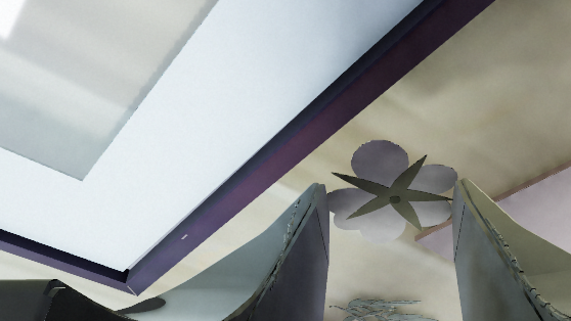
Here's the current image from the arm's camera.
Query: how much left or right till im lined up with the white mat insert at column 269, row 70
(Unit: inches)
Result: 1.1 in left.
Query: how far is the white mat insert in front of gripper along the direction its pointing
(Unit: inches)
Result: 1.1 in.
